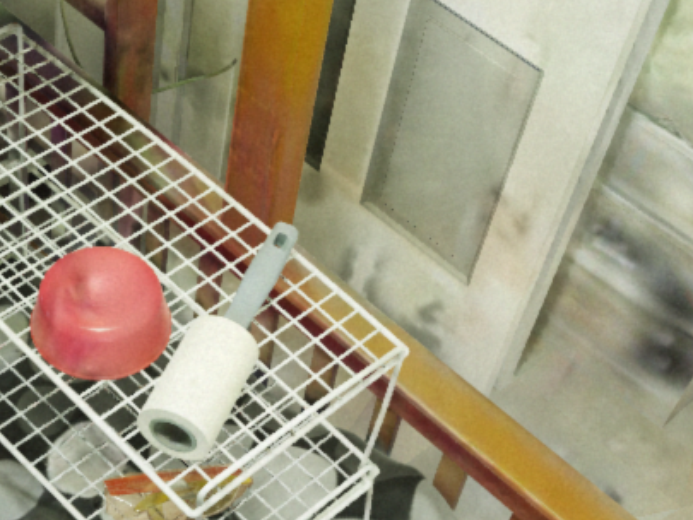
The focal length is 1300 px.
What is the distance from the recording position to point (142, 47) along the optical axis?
5.354 ft

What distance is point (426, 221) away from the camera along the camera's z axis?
2485mm

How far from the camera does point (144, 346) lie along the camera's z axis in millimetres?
1053

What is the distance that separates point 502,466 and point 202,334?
1.405ft

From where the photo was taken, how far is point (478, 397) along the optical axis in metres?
1.381

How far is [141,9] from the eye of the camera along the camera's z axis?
1.589m

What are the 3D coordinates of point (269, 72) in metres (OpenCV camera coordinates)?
(-0.078, -0.188, 1.319)

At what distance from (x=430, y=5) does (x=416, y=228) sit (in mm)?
456

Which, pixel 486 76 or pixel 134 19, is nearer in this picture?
pixel 134 19

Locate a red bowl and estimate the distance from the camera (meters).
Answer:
(91, 337), 1.026 meters

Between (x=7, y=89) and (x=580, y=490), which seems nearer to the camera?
(x=580, y=490)

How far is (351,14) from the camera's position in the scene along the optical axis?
2389 millimetres

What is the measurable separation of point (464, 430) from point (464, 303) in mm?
1173

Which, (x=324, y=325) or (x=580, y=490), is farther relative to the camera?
(x=324, y=325)

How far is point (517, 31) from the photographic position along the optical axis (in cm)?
213.7

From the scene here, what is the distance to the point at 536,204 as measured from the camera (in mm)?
2270

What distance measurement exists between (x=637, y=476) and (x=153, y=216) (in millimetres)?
1311

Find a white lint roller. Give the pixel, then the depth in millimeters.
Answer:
[213, 368], 1002 millimeters

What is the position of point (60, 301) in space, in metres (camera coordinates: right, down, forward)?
(-0.229, 0.034, 1.038)
